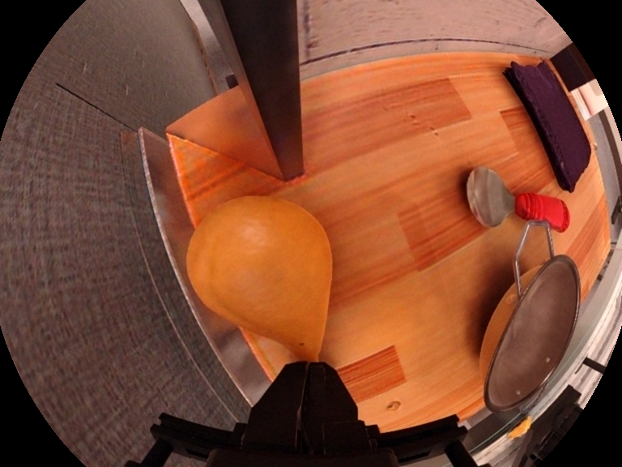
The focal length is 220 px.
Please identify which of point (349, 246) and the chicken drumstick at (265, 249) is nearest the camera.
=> chicken drumstick at (265, 249)
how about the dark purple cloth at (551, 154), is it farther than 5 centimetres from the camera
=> yes
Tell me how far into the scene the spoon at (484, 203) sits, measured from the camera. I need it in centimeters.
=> 9.4
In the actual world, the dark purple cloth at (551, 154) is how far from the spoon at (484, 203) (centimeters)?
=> 9.5
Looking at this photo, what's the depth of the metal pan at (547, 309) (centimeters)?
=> 8.7
